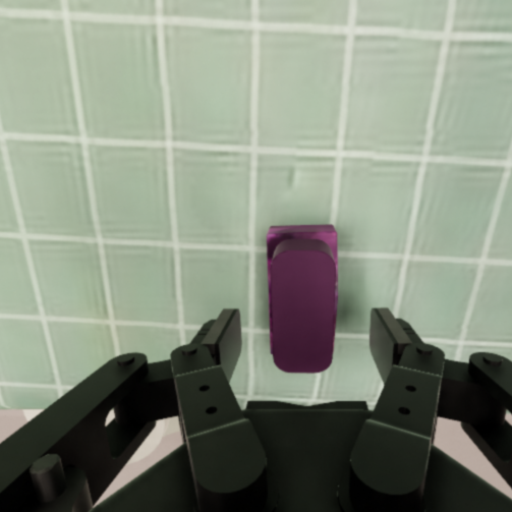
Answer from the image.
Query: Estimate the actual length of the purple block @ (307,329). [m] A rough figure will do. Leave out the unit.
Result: 0.07
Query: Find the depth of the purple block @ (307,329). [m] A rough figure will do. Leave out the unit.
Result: 0.14
